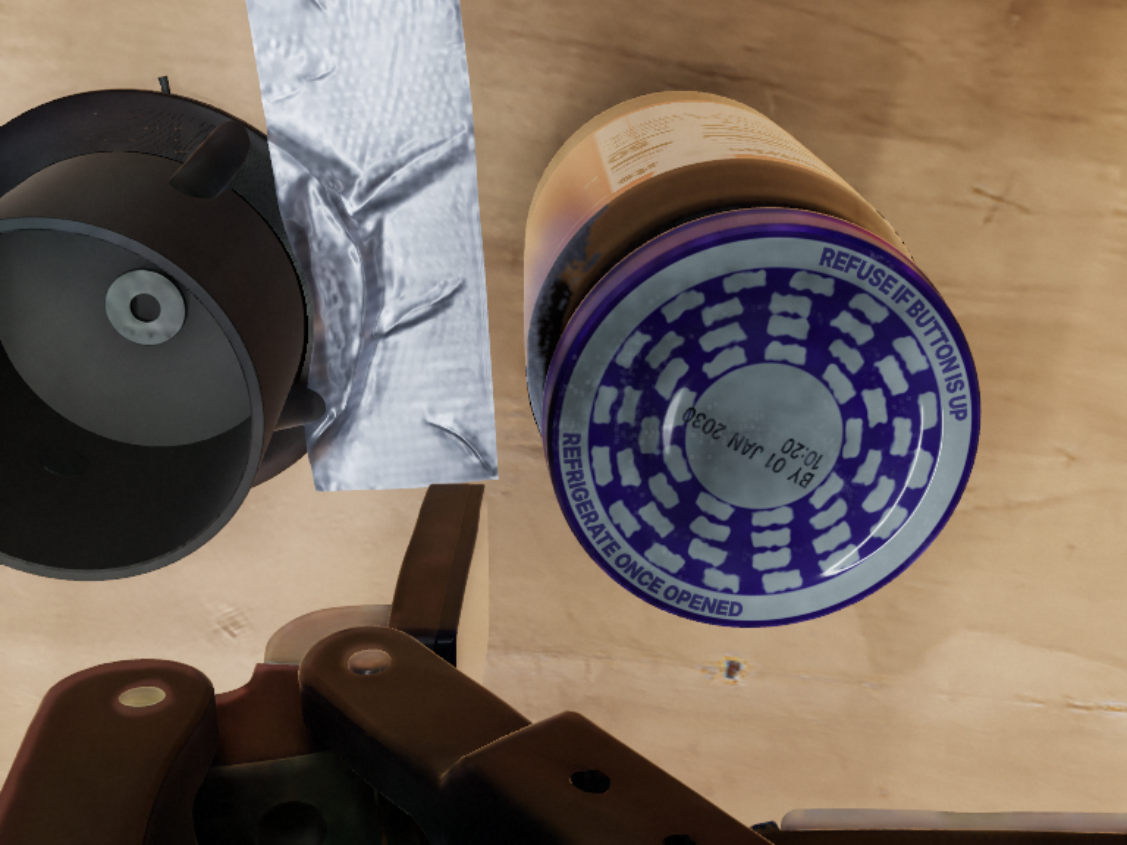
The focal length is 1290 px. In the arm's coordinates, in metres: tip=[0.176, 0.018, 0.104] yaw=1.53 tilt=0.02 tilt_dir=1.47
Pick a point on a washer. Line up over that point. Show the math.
Washer: at (126, 319)
Where the gripper would land: (764, 447)
Gap right in the image ≈ -0.132 m
Gap up in the image ≈ -0.018 m (measured in the arm's xy plane; from this camera angle, the point appears above the landing spot)
Image right, in the arm's axes = (cos(yaw), sin(yaw)) = (cos(1.53), sin(1.53)) = (0.041, 0.999)
Image up, in the arm's axes = (-sin(yaw), cos(yaw)) = (-0.999, 0.041)
Move = gap right × image right + gap up × image up = -0.132 × (0.041, 0.999) + (-0.018) × (-0.999, 0.041) = (0.013, -0.133) m
Goal = tip + move = (0.176, 0.018) + (0.013, -0.133) = (0.189, -0.115) m
Distance to move = √(0.013² + (-0.133)²) = 0.134 m
Lined up before the move (within 0.02 m)? 0.134 ≥ 0.02, so no
